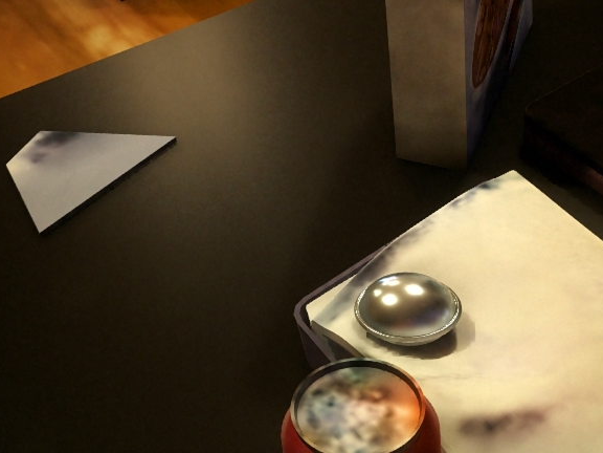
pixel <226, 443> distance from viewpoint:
67 cm.
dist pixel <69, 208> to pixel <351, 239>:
18 cm.
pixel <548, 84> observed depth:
88 cm.
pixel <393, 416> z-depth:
52 cm.
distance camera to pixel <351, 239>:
78 cm.
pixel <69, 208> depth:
81 cm.
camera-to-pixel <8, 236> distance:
80 cm.
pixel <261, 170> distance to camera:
83 cm.
